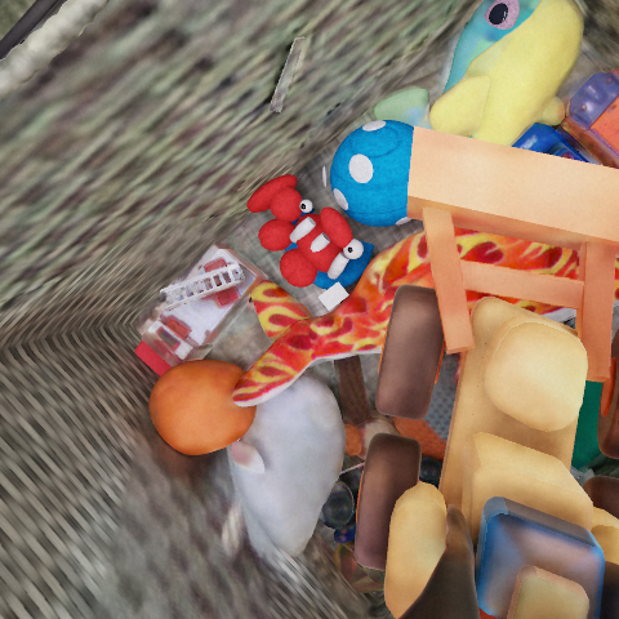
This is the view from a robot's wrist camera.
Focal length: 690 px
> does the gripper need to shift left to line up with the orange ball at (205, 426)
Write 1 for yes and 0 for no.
1
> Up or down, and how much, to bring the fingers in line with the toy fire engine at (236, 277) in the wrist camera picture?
up 70 millimetres
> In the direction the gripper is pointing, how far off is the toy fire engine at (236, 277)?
376 millimetres
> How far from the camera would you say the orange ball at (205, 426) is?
505 millimetres
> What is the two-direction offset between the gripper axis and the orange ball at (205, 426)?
left 181 millimetres, down 40 millimetres
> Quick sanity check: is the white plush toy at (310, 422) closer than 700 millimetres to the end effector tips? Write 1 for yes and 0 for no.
1
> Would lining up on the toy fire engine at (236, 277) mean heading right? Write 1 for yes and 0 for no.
0
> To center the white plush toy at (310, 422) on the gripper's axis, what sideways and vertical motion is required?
left 106 millimetres, down 39 millimetres
